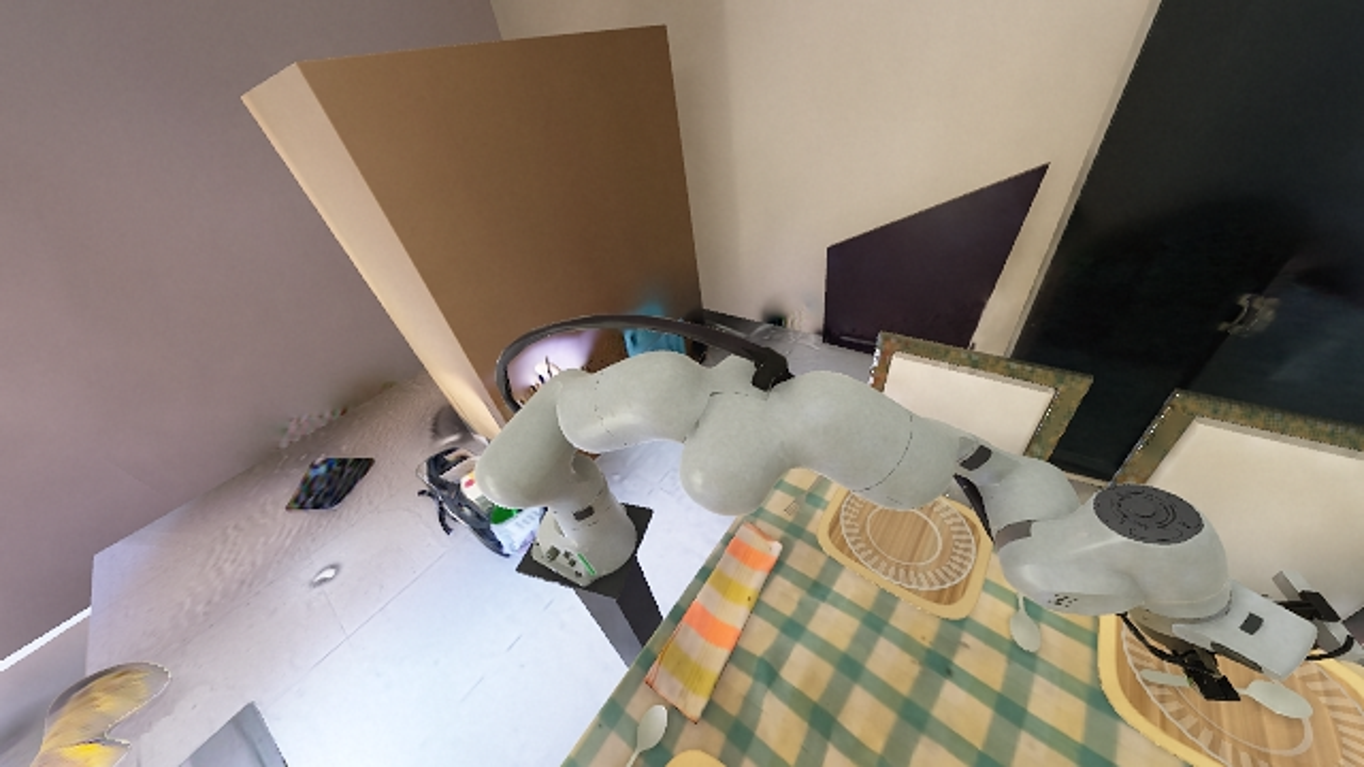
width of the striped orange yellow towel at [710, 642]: 0.096 m
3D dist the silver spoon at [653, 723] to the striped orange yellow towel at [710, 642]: 0.141 m
